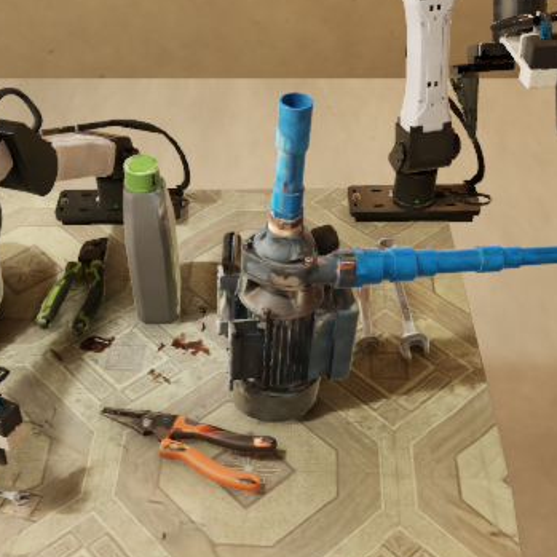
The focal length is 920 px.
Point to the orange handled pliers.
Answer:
(182, 430)

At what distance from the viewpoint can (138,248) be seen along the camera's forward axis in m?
1.17

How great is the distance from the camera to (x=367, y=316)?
1286 mm

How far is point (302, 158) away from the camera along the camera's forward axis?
947 mm

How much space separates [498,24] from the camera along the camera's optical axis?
3.229ft

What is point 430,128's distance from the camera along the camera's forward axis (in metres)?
1.34

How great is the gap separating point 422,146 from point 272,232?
423 mm

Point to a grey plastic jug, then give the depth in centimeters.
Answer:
(152, 208), 113.9 centimeters

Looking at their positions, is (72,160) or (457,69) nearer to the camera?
(457,69)

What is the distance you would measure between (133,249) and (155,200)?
0.260 ft

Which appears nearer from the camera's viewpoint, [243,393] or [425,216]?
[243,393]

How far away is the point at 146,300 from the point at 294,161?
15.02 inches

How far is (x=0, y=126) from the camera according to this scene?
3.383 ft

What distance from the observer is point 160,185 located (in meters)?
1.15

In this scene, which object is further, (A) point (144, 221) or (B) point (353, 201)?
(B) point (353, 201)

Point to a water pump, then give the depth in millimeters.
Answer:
(267, 307), 1037 millimeters

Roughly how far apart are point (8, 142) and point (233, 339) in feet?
1.11

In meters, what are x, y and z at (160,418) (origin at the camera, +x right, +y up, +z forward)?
(-0.146, -0.174, 1.133)

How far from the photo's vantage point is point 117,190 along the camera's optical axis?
55.34 inches

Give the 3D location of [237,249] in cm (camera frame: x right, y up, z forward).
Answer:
(-6.1, 4.2, 136.2)
